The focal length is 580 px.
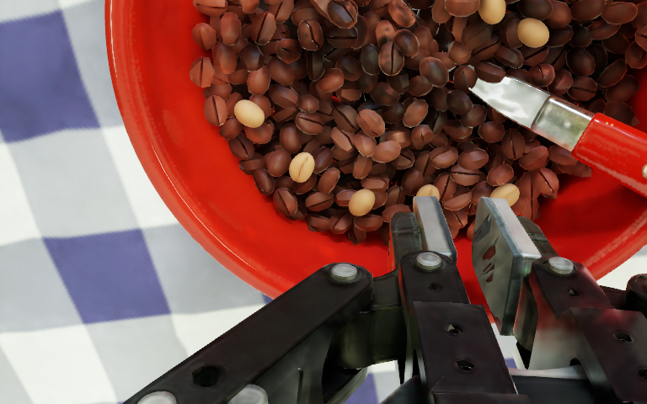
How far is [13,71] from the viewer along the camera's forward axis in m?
0.210

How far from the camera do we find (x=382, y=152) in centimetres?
18.3

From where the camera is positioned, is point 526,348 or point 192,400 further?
point 526,348

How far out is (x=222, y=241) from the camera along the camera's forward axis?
171 mm

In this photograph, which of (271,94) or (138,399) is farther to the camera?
(271,94)

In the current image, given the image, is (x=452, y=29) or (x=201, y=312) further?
(x=201, y=312)

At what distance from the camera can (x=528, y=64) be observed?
0.172 metres

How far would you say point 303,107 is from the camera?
0.594 ft

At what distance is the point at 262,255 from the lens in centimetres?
17.8

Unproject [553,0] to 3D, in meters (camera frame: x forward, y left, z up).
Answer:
(0.167, -0.066, 0.058)

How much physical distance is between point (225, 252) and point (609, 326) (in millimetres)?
108

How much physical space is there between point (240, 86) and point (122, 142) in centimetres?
6.3

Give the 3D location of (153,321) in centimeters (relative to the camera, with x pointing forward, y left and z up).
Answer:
(25.4, 7.4, -5.2)

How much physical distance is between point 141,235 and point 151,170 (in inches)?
3.23

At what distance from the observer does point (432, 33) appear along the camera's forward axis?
17.9 centimetres

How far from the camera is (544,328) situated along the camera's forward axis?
0.112 metres
